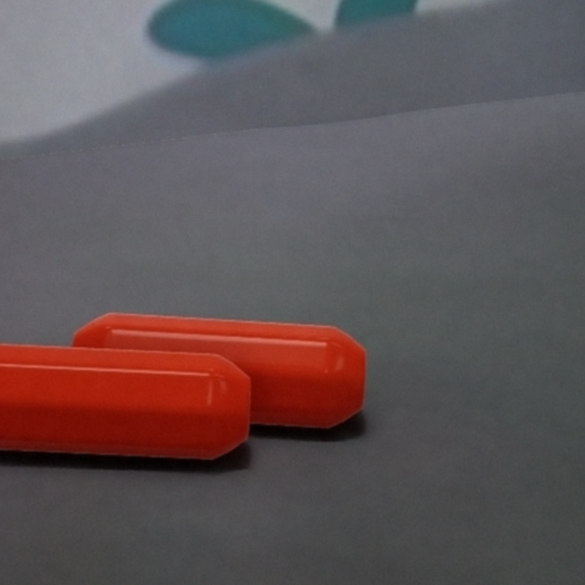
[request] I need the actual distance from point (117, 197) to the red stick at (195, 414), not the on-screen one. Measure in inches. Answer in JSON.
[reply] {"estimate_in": 6.3}
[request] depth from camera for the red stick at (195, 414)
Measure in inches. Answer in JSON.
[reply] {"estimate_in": 17.4}
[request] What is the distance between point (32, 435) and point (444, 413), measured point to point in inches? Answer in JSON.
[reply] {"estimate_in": 3.3}
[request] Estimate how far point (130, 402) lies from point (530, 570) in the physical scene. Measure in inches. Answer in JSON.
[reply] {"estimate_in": 3.0}
